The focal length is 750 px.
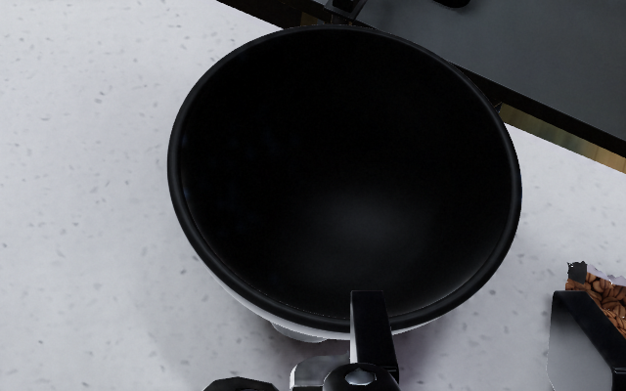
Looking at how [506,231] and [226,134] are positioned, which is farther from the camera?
[226,134]

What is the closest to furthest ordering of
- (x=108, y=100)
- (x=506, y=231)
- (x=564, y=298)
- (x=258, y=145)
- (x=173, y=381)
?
(x=564, y=298), (x=506, y=231), (x=173, y=381), (x=258, y=145), (x=108, y=100)

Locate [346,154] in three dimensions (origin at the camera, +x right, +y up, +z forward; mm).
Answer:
(14, 17, 311)

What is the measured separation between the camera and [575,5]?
50.1 cm

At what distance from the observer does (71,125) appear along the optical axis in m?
0.321

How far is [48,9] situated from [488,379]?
25.5cm

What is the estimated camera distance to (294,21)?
2.027 feet

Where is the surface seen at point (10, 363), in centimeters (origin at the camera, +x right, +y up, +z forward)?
(-10.9, -6.0, 27.0)

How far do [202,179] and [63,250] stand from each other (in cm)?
6.7

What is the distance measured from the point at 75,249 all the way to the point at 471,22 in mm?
302

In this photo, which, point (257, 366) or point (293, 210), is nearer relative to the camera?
point (257, 366)

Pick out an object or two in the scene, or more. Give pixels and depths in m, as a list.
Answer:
- black bowl (325, 129): 0.309 m

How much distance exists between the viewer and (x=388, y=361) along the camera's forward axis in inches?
5.20

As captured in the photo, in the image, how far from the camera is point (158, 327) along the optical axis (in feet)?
0.927

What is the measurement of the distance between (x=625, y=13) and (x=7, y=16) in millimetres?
386

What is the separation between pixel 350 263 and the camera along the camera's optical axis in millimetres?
295

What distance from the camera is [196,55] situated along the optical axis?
34.7 centimetres

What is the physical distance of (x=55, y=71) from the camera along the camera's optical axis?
0.334 m
